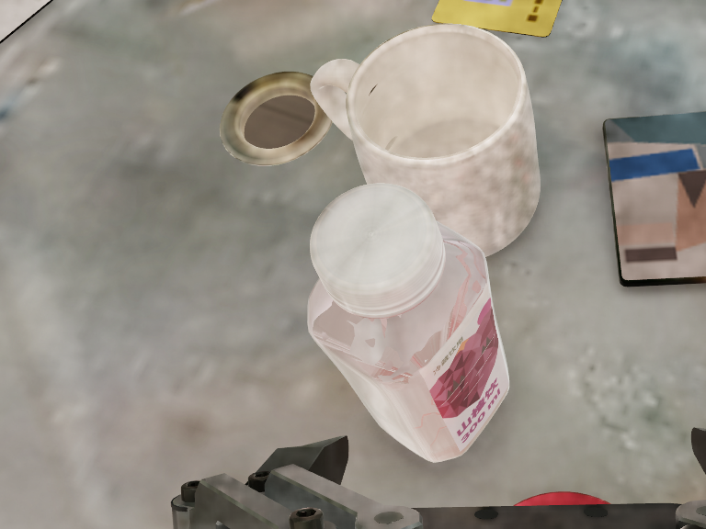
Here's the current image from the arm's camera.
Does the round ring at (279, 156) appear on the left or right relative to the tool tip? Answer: Left.
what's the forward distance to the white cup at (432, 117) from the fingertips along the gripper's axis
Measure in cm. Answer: 20.7cm.
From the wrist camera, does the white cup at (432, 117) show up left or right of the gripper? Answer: Left.
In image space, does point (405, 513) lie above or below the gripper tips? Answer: Below.
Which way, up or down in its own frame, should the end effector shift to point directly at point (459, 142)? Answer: Up.
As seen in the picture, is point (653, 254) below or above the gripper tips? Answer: Above.
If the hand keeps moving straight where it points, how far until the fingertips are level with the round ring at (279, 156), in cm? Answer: 23.2cm.
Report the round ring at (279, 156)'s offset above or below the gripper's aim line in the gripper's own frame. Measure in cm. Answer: 10.0cm up.
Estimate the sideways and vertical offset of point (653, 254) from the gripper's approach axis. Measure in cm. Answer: 8.0cm right and 4.4cm up.
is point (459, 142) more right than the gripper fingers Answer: No.
